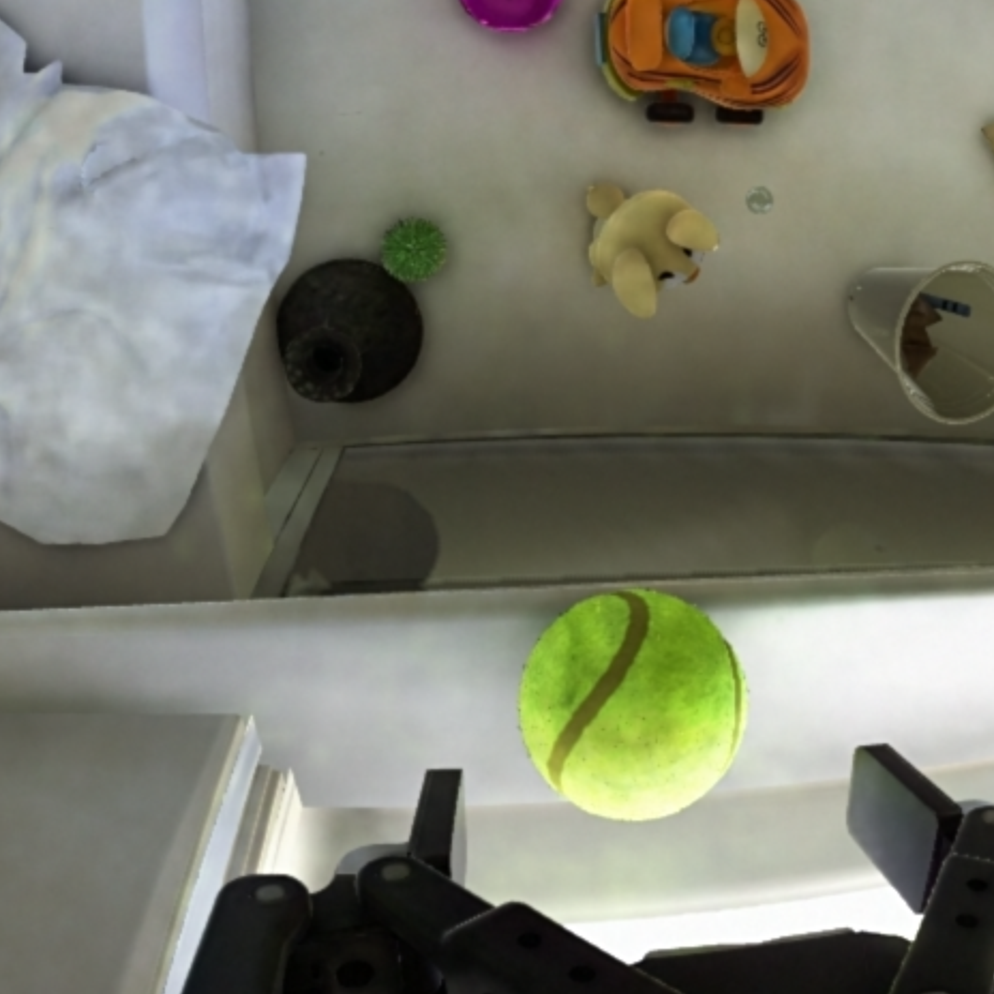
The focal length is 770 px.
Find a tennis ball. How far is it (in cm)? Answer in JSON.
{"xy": [620, 727], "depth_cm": 17.9}
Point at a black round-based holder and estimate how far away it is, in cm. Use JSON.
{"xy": [345, 345], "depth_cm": 37.7}
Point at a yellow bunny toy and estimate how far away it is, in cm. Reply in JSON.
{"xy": [654, 221], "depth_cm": 34.3}
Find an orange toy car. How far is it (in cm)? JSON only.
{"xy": [697, 41], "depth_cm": 33.1}
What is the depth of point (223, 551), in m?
0.30
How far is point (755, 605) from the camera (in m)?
0.23
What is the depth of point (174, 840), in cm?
20.3
